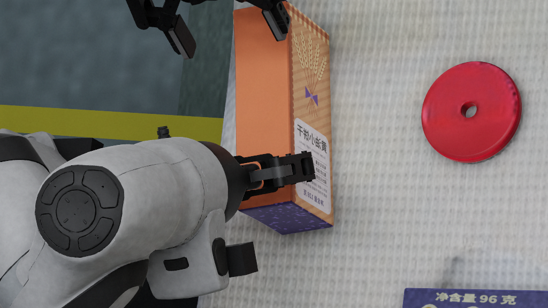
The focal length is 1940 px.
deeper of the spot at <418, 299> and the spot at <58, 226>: The spot at <418, 299>.
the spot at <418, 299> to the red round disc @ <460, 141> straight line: 0.5 ft.
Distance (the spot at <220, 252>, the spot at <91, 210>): 0.6 ft.
